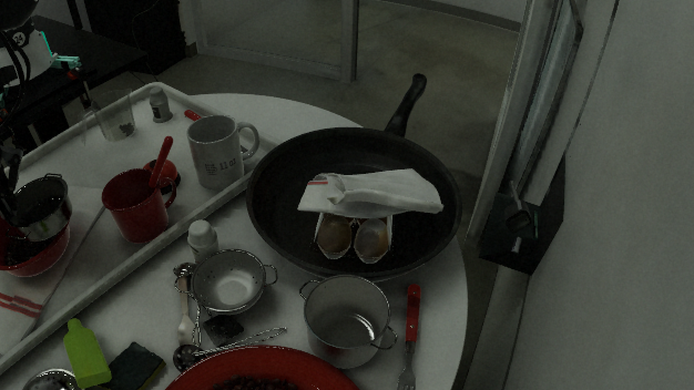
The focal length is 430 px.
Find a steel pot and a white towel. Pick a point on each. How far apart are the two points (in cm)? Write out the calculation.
Steel pot: pixel (40, 212), depth ≈ 54.5 cm
White towel: pixel (345, 188), depth ≈ 52.1 cm
Difference in the image plane ≈ 43.5 cm
Depth difference = 54.5 − 52.1 = 2.4 cm
Distance = √(difference in the image plane² + depth difference²) = √(43.5² + 2.4²) = 43.6 cm
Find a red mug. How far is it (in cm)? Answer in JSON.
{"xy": [152, 214], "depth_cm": 58.6}
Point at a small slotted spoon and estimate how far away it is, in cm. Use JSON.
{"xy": [185, 348], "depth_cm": 49.0}
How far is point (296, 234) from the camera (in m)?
0.618
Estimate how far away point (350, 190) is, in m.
0.507
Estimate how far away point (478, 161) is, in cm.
186.8
